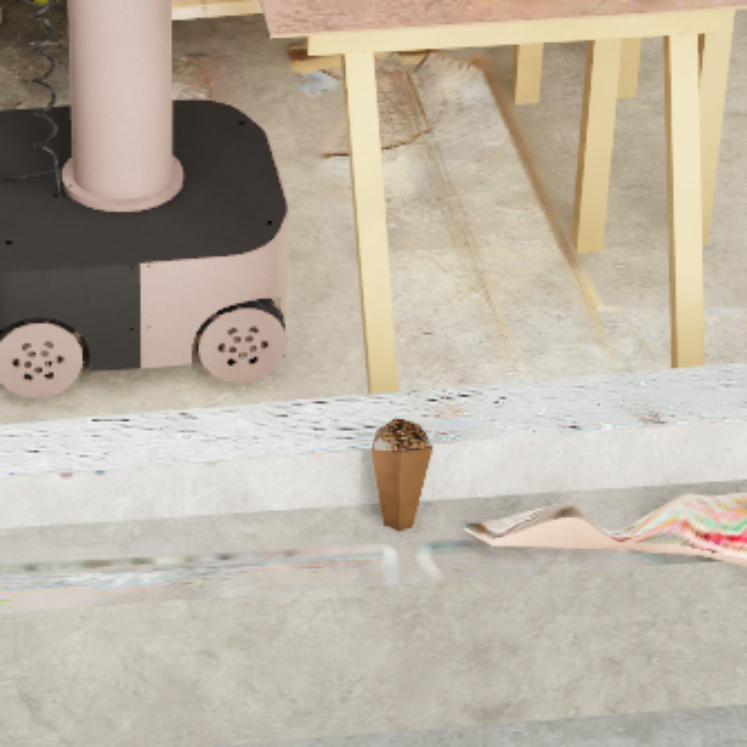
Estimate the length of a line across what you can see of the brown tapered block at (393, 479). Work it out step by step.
Actual size ≈ 13.2 cm
Edges: (383, 522), (408, 421)
Apparent size = √((408 − 383)² + (522 − 421)²) = 104 px
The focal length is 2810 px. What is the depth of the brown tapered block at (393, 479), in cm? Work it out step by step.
Distance from the camera = focal length × actual size / apparent size = 2810 × 13.2 / 104 = 356.7 cm
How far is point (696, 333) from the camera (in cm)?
397.7
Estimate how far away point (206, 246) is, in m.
4.260
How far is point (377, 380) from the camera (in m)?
3.980
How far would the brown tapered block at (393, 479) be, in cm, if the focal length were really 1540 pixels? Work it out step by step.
Distance from the camera = focal length × actual size / apparent size = 1540 × 13.2 / 104 = 195.5 cm
